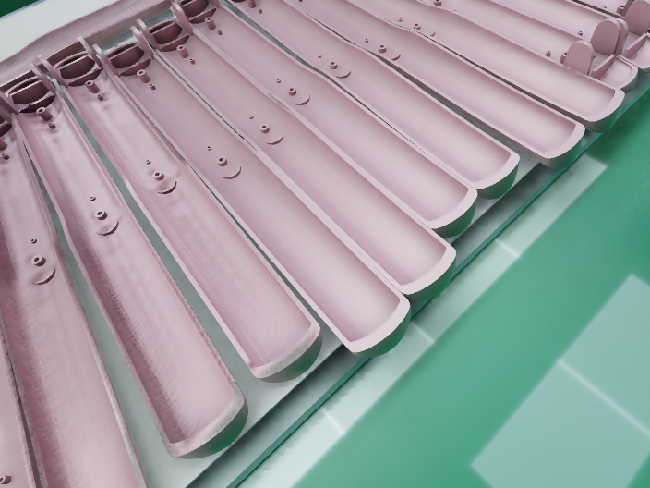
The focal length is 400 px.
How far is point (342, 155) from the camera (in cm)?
19.5
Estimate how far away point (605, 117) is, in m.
0.194
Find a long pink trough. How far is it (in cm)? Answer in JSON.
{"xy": [340, 274], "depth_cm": 17.3}
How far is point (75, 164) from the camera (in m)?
0.222
